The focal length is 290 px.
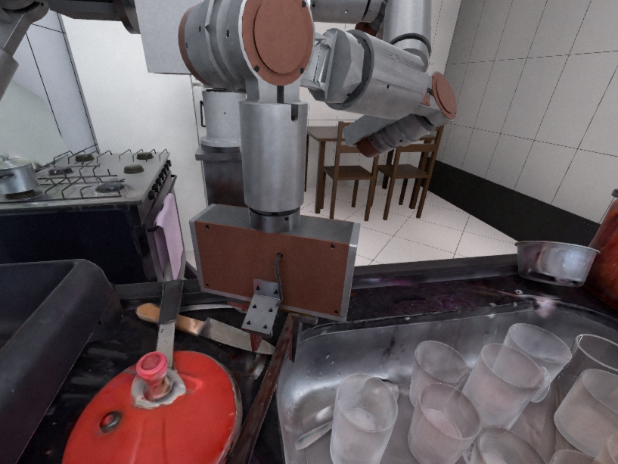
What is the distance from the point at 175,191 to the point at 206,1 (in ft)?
6.41

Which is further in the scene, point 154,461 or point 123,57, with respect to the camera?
point 123,57

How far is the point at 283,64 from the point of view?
196 millimetres

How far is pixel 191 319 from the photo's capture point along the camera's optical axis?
0.41 metres

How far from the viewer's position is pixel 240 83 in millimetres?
210

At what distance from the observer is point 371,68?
0.27 m

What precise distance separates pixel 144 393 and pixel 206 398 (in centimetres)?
6.4

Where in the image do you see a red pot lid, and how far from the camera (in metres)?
[154, 409], 0.279 metres

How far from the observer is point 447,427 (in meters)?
0.40

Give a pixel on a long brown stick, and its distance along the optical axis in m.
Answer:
(266, 391), 0.321 m

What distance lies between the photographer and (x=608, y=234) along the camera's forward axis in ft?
1.72

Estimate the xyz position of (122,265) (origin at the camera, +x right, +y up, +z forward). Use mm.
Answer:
(-676, -120, 979)

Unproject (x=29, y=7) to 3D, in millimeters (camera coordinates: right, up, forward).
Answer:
(-559, 448, 531)

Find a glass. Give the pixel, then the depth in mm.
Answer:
[439, 434], 347 mm

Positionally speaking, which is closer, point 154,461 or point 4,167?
point 154,461

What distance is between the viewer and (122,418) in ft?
0.88

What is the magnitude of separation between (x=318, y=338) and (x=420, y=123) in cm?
35.9

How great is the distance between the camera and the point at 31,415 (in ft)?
0.78

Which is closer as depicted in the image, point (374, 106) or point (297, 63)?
point (297, 63)

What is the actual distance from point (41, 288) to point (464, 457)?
2.026 feet
